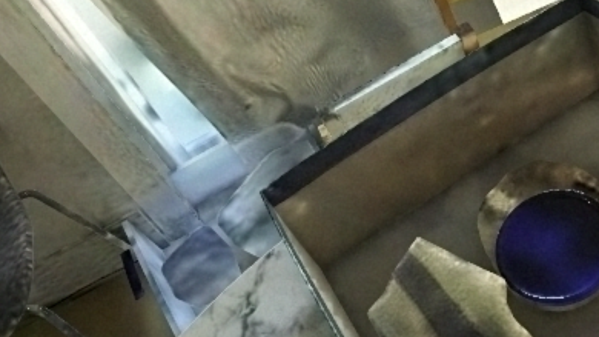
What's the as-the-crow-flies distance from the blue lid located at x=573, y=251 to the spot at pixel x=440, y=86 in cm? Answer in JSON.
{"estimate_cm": 17.4}

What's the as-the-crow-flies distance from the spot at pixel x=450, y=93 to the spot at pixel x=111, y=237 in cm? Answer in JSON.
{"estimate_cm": 127.5}

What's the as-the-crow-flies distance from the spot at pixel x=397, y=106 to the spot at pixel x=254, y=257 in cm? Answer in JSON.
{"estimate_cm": 119.2}

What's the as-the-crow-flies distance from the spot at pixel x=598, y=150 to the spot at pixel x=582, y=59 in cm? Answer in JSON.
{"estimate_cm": 8.1}

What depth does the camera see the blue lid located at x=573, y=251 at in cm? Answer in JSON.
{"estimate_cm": 51.1}

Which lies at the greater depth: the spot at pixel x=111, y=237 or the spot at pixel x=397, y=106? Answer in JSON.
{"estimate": "spot at pixel x=111, y=237"}

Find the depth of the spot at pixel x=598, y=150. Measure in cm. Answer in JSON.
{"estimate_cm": 63.3}

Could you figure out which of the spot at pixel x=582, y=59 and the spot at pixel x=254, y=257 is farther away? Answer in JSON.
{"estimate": "spot at pixel x=254, y=257"}

